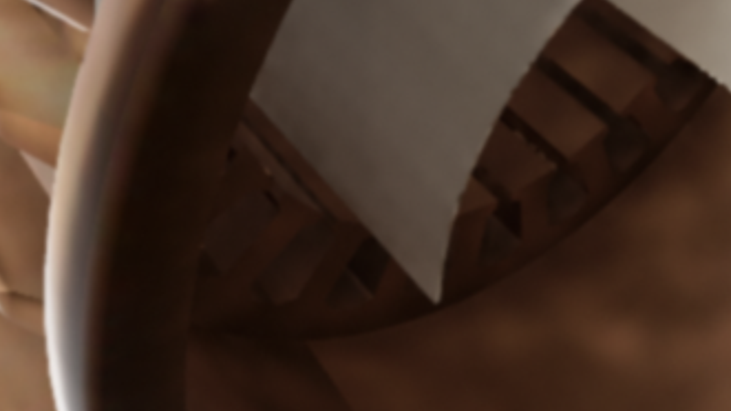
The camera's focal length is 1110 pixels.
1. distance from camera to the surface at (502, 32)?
0.101 m
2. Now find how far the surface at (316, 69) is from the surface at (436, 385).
0.049 m
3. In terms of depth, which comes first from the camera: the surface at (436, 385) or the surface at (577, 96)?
the surface at (436, 385)
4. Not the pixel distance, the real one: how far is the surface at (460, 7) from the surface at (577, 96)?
0.073 m
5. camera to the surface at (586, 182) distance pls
0.160 m
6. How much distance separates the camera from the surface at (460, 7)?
0.105 m
